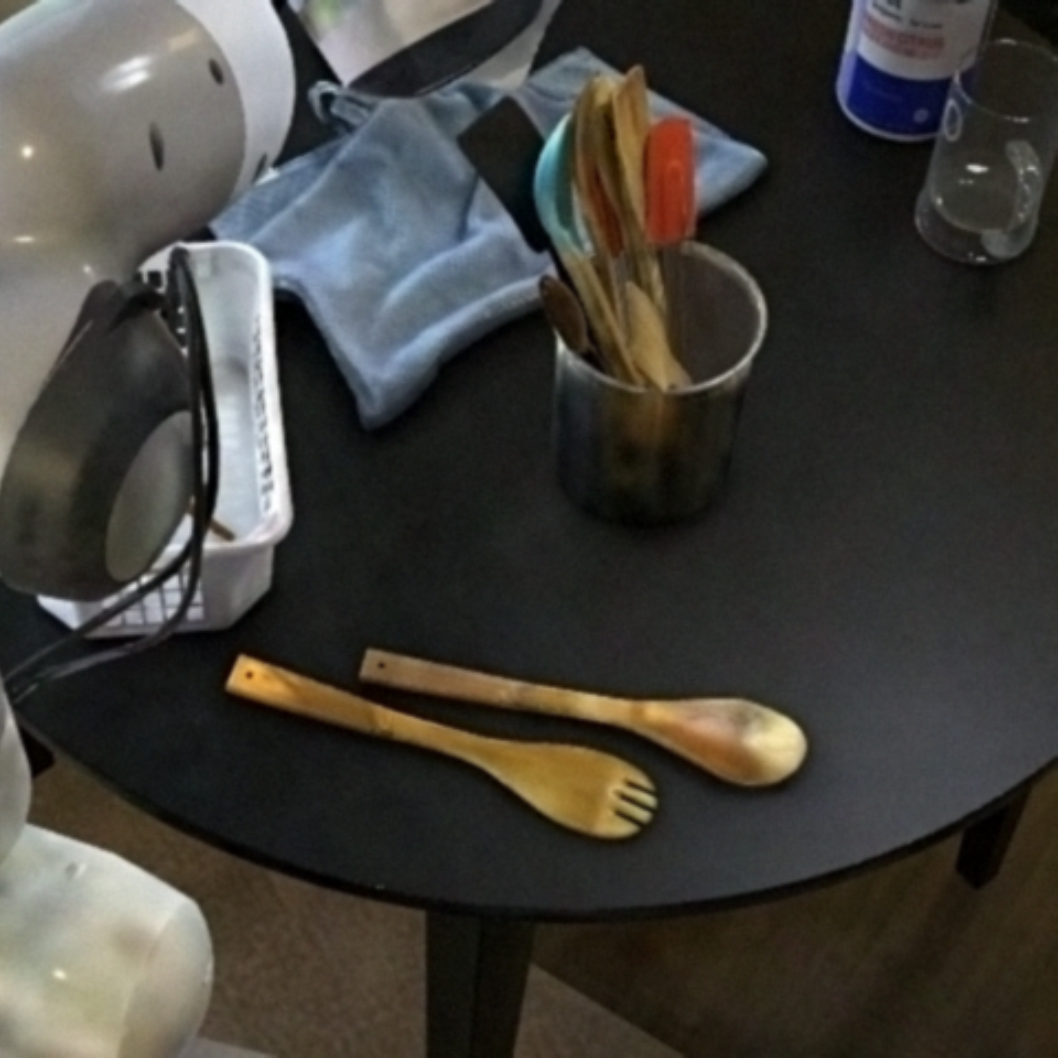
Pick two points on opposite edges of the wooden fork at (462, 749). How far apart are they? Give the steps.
True size ≈ 29.5 cm
Opposite edges: (231, 672), (647, 811)
Size in pixels = √((647 - 231)² + (811 - 672)²) = 439 px
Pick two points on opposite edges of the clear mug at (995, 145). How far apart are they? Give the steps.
True size ≈ 17.2 cm
Opposite edges: (963, 262), (1025, 41)
Size in pixels = √((1025 - 963)² + (262 - 41)²) = 230 px
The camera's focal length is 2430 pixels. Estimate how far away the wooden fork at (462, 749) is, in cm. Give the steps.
Depth = focal length · true size / size in pixels = 2430 · 29.5 / 439 = 163.3 cm
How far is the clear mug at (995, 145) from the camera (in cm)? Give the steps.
Depth = focal length · true size / size in pixels = 2430 · 17.2 / 230 = 181.7 cm
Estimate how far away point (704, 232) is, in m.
1.912
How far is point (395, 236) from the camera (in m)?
1.896
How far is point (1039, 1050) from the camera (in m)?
2.305
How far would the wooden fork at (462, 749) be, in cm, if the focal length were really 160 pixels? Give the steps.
Depth = focal length · true size / size in pixels = 160 · 29.5 / 439 = 10.8 cm
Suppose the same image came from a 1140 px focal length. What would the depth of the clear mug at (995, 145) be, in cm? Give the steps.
Depth = focal length · true size / size in pixels = 1140 · 17.2 / 230 = 85.3 cm
